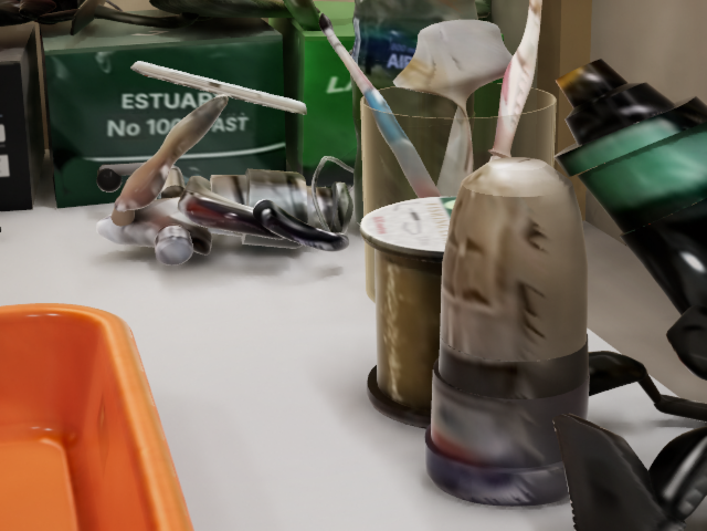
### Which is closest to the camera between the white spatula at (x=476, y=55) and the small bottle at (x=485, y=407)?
the small bottle

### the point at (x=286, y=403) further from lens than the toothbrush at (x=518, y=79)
nope

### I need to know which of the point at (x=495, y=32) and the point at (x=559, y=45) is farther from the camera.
the point at (x=559, y=45)

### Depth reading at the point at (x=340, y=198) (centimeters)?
71.9 cm

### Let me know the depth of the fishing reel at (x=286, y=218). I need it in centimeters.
67.1 cm

